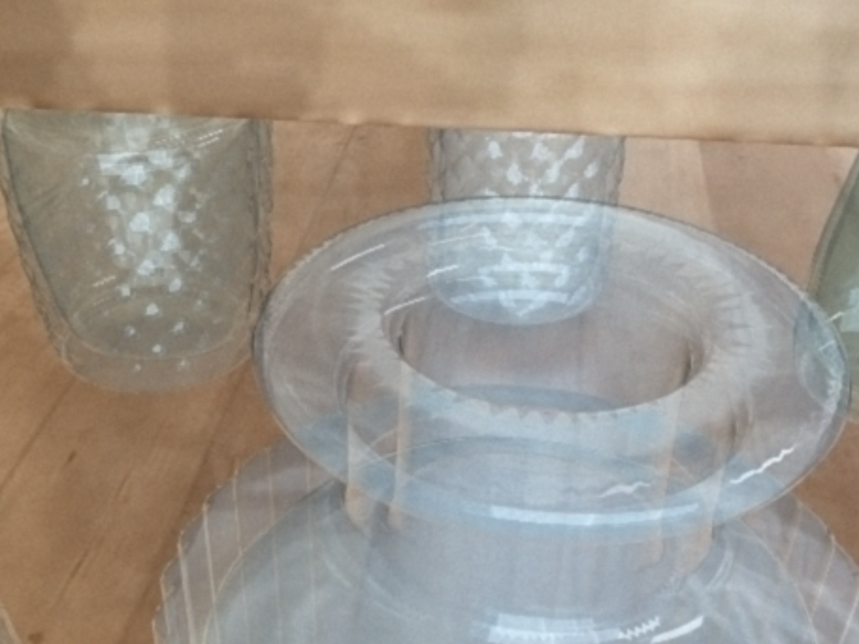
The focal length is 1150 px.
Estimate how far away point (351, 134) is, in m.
0.467
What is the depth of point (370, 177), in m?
0.432
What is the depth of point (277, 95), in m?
0.073
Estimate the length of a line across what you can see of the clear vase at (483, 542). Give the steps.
Actual span ≈ 4.9 cm
Edges: (178, 542), (837, 542)
Span in the image = 837 - 178 = 659 px
